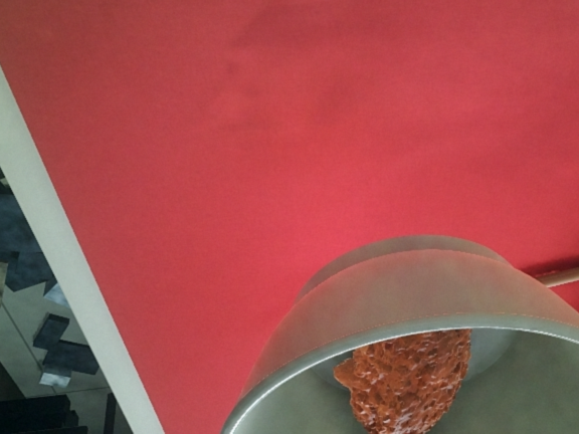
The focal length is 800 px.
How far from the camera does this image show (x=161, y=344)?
458 millimetres

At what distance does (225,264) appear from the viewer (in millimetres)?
412

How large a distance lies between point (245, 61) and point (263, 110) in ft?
0.085

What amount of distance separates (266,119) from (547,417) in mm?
166

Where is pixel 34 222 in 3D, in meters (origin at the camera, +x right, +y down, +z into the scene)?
(-0.122, 0.003, 0.389)

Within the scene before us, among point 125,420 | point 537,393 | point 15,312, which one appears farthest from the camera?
point 125,420

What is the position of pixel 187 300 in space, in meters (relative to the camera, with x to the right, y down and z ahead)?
(-0.054, 0.045, 0.431)

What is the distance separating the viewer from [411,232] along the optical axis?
40.5cm

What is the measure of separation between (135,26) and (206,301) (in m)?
0.170

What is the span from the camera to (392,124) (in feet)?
1.158

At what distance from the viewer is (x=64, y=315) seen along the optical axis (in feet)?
5.351

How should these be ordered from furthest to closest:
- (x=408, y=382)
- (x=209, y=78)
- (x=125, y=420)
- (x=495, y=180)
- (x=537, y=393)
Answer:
1. (x=125, y=420)
2. (x=495, y=180)
3. (x=209, y=78)
4. (x=537, y=393)
5. (x=408, y=382)

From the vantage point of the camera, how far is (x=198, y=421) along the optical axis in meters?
0.520

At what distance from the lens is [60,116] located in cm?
34.0

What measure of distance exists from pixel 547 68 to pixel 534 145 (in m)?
0.043

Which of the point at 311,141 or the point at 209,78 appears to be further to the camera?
the point at 311,141

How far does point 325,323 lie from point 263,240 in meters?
0.194

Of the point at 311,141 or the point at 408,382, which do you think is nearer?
the point at 408,382

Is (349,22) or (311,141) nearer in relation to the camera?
(349,22)

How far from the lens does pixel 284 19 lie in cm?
31.2

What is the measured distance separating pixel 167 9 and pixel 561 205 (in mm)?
216

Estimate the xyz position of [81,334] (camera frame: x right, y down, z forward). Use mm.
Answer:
(-429, 242, 1677)

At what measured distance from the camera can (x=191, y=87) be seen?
1.094 feet
